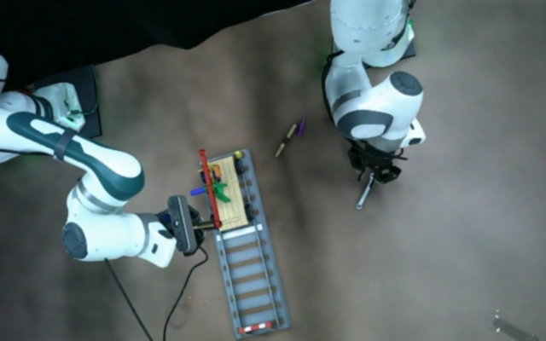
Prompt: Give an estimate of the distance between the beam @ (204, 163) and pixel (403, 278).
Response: About 0.61 meters

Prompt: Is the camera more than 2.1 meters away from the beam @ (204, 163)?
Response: No

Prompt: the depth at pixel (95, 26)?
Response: About 1.26 meters

